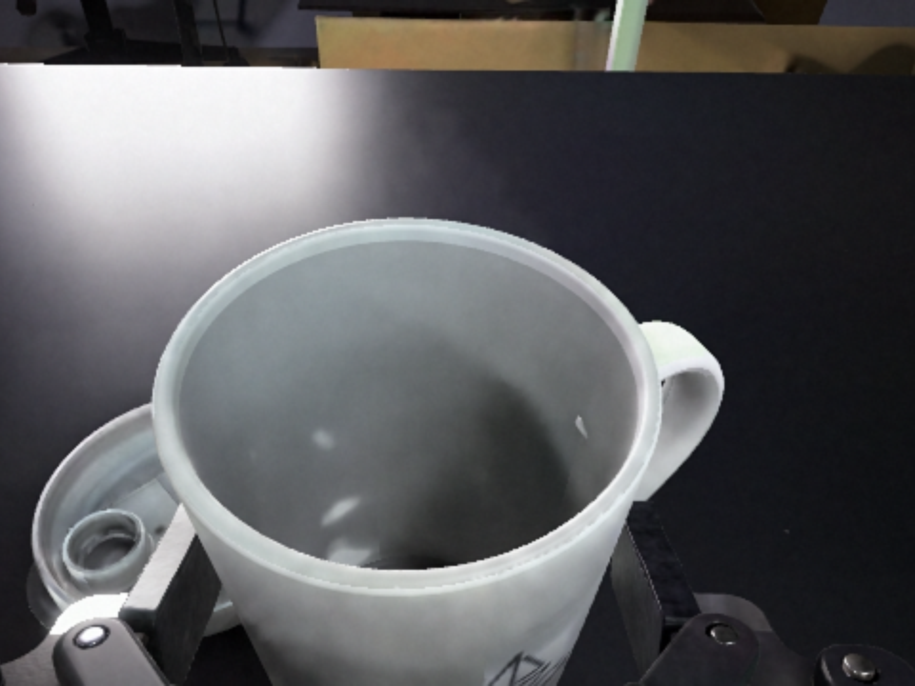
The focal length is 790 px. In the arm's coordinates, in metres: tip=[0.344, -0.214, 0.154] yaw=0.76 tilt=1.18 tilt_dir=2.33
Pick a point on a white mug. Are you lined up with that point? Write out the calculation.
White mug: pixel (384, 530)
Going straight down, the gripper lands at: (422, 625)
Gap right in the picture ≈ -0.013 m
Gap up in the picture ≈ 0.022 m
Picture right, in the arm's axes = (cos(yaw), sin(yaw)) = (cos(0.76), sin(0.76)) = (0.725, 0.689)
Picture up, in the arm's axes = (-sin(yaw), cos(yaw)) = (-0.689, 0.725)
Move = gap right * picture right + gap up * picture up = -0.013 * (0.725, 0.689) + 0.022 * (-0.689, 0.725) = (-0.025, 0.007) m
New position = tip + move = (0.344, -0.214) + (-0.025, 0.007) = (0.319, -0.207) m
Distance to move = sqrt((-0.025)^2 + 0.007^2) = 0.026 m
Lined up (within 0.02 m)? 0.026 >= 0.02, so no
